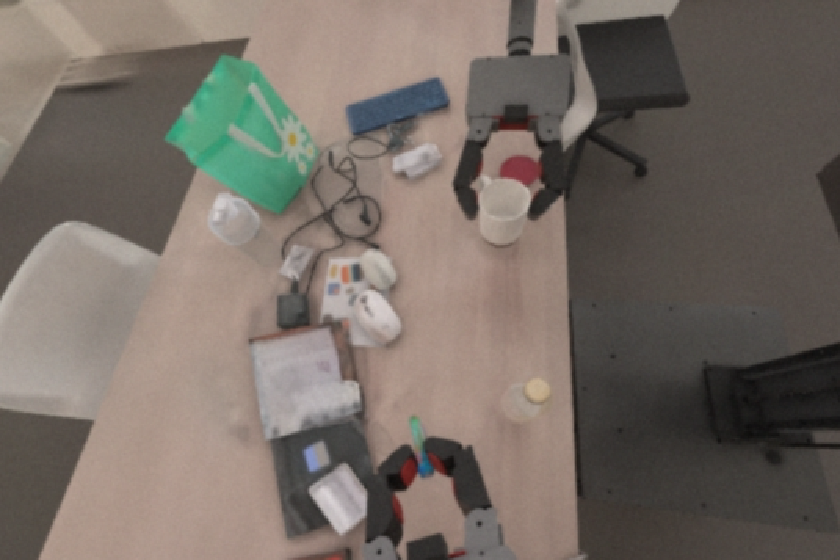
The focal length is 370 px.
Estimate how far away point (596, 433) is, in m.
0.94
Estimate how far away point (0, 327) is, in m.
0.76
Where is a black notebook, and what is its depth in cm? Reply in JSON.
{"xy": [290, 454], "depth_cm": 69.8}
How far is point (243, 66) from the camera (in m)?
0.82
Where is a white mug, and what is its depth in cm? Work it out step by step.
Position in the image: (508, 204)
Endpoints: (504, 178), (504, 247)
Size in the image = 247 - 178 = 69 px
Physical size ≈ 12.6 cm
Distance from the camera = focal length × physical size / size in the image = 370 × 12.6 / 69 = 67.6 cm
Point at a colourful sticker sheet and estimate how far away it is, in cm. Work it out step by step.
Position in the image: (337, 295)
Endpoints: (352, 338), (358, 257)
Size in the image = √((358 - 352)² + (338 - 257)²) = 81 px
Physical size ≈ 18.7 cm
Distance from the camera = focal length × physical size / size in the image = 370 × 18.7 / 81 = 85.4 cm
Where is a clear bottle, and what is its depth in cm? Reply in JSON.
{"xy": [519, 402], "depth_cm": 50.6}
